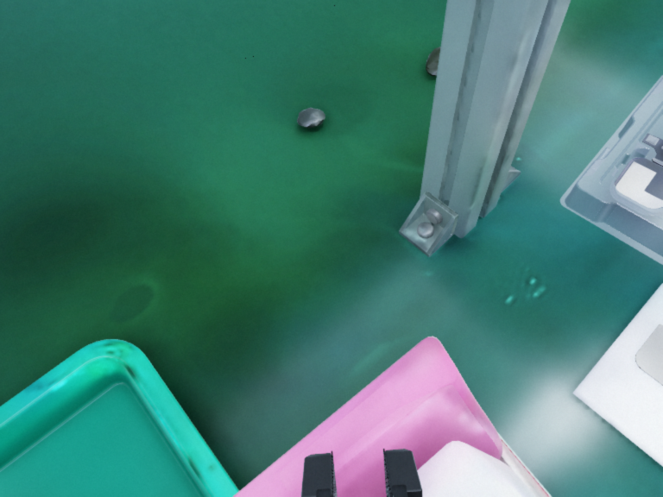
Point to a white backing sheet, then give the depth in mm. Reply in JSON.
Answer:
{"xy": [640, 393], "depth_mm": 325}

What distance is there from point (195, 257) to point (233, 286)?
1.55 inches

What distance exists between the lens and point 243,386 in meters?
0.345

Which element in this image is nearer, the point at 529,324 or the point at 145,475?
the point at 145,475

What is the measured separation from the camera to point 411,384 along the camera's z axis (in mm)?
208

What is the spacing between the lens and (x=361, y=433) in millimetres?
200

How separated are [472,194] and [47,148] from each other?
355mm

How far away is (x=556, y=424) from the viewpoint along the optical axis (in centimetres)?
32.1

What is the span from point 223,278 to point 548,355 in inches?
8.87

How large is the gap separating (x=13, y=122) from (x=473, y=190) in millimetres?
402

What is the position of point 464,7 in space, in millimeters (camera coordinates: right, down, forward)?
(62, -111, 247)

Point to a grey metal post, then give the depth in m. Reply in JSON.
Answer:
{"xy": [516, 42], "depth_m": 0.239}

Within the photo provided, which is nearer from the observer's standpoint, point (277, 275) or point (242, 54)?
point (277, 275)

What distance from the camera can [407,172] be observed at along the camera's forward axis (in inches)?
16.53

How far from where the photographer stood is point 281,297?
374mm

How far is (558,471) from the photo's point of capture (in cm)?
30.9

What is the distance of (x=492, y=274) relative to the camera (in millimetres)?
372

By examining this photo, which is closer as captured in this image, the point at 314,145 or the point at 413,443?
the point at 413,443

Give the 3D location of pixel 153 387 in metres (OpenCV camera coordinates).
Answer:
(-0.106, 0.083, 0.317)
